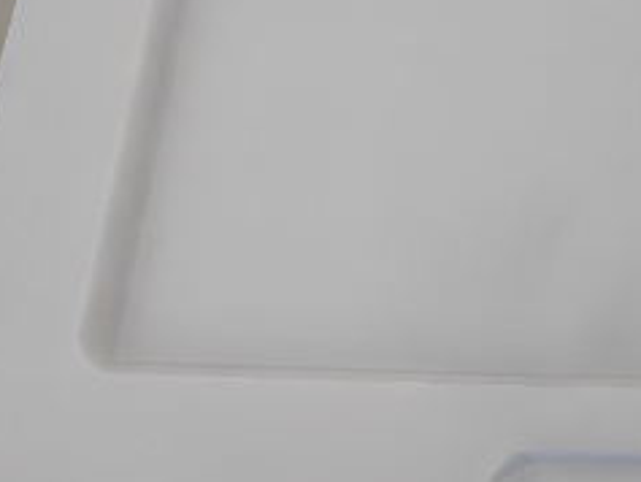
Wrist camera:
### Quick check: how far is the spot at pixel (12, 79) from the spot at pixel (401, 467), in centimetres? Format: JSON
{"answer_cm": 7.8}

### Where along the depth axis is the spot at pixel (458, 77), counting from the camera, in centimetres? Format: JSON
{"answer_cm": 21.8}

### How far does the camera sit from the spot at pixel (228, 456), in centimetres? Format: JSON
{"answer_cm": 19.2}

### I'd like to know the distance between the spot at pixel (60, 136) and the spot at pixel (458, 77). Give it in centimetres. Format: JSON
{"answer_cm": 5.0}

### What's the camera's distance to the spot at pixel (585, 147), in centimetres? Format: JSON
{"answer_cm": 20.8}

